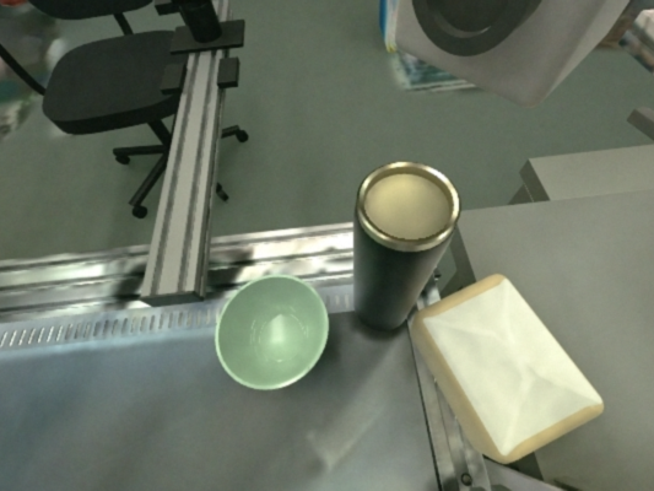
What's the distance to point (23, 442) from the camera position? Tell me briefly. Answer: About 12.5 inches.
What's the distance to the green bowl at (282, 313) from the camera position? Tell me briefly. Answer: About 13.8 inches.
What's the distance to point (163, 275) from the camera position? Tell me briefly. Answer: About 13.8 inches.
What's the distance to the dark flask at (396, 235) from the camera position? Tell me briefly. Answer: About 6.8 inches.
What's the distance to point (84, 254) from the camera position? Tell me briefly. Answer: About 16.6 inches.
